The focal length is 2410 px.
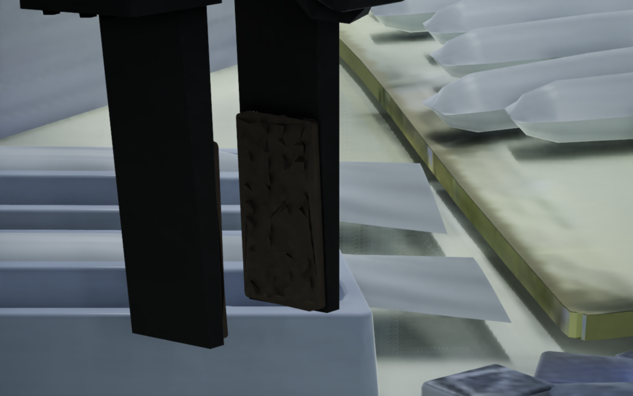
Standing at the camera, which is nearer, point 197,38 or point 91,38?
point 197,38

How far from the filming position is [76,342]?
65.4 centimetres

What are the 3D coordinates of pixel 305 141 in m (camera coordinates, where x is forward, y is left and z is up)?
(0.557, 0.002, 0.013)

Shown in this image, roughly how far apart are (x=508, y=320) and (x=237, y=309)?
3.70 inches

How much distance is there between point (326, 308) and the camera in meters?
0.565

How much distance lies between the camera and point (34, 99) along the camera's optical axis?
1.000m

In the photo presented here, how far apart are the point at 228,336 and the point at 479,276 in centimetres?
11.7

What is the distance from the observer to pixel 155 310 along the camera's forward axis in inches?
21.53

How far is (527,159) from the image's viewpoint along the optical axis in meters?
0.902

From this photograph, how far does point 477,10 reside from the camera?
3.569ft

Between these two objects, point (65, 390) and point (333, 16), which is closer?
point (333, 16)

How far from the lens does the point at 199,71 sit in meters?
0.525

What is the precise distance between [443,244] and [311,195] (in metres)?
0.289

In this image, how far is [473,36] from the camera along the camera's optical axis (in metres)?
1.021

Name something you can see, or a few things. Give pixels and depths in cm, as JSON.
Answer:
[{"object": "blue-grey block", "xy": [598, 368], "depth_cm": 65.3}]

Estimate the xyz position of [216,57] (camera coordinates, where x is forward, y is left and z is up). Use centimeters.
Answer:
(114.0, 4.7, 6.7)

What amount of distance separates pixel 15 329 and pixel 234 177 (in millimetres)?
179

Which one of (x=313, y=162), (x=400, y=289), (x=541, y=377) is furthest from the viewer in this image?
(x=400, y=289)
